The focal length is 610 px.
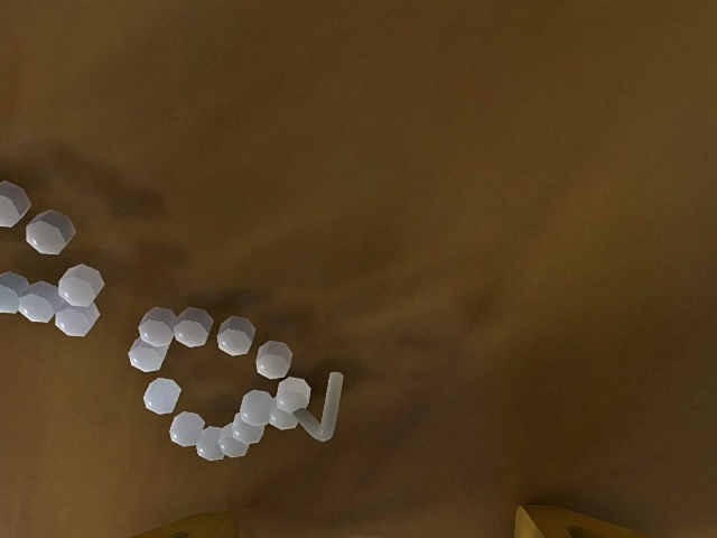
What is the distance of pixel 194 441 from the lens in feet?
0.248

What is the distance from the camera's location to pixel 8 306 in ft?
0.207

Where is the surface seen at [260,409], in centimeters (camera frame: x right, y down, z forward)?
(-1.2, 1.7, 7.2)

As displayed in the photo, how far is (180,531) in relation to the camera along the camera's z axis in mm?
82

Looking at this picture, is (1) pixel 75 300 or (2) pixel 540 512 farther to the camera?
(2) pixel 540 512

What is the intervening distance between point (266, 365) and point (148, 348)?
0.52 inches

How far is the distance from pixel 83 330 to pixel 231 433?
0.073 feet

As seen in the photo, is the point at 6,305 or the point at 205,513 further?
the point at 205,513

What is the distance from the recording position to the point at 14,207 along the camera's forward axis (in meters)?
0.057

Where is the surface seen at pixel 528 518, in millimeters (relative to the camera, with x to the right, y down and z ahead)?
(23, 34, 84)

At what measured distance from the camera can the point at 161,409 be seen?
0.072 meters

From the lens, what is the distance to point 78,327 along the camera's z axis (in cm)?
6.4

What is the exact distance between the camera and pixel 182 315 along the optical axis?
0.220ft

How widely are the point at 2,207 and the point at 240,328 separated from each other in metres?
0.026

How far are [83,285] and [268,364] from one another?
0.021 meters

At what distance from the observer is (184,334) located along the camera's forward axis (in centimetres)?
6.6
